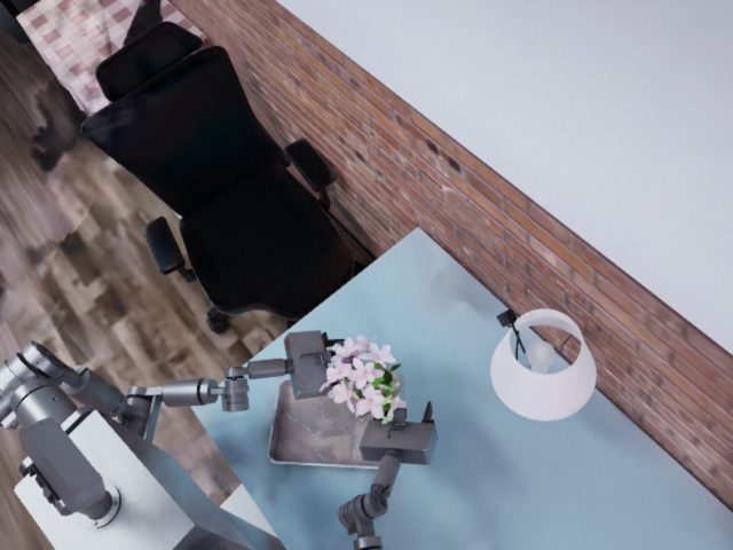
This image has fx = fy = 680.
Depth reading at the black office chair seen at column 202, row 170? About 2.41 metres
What's the z-distance of the spot at pixel column 69, row 284 from the camera? About 3.04 metres
Does the camera see the spot at pixel column 142, row 262 at a greater distance than the potted pink flowers seen at column 377, row 393? Yes or no? Yes
which is deeper the spot at pixel column 73, row 47 or the spot at pixel column 341, row 409 The spot at pixel column 73, row 47
